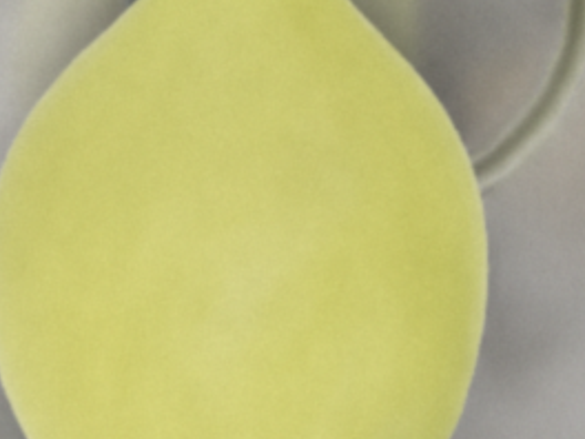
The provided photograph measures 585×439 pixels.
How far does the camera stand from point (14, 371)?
129 millimetres

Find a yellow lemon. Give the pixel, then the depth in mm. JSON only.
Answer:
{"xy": [154, 320], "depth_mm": 118}

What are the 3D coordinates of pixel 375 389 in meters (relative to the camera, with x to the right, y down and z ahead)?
(0.006, 0.012, 0.121)

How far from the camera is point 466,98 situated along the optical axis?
0.154 m

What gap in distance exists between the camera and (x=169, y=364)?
11.9cm

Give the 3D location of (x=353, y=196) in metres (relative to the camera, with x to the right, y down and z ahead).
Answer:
(0.004, -0.002, 0.118)

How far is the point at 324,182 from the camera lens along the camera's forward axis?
0.118 metres

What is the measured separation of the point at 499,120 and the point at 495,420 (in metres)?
0.033

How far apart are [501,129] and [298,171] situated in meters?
0.043

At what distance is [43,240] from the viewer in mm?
123

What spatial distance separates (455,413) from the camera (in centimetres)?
13.1

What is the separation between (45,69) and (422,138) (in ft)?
0.133

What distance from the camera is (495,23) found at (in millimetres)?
150

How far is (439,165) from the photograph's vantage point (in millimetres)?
123
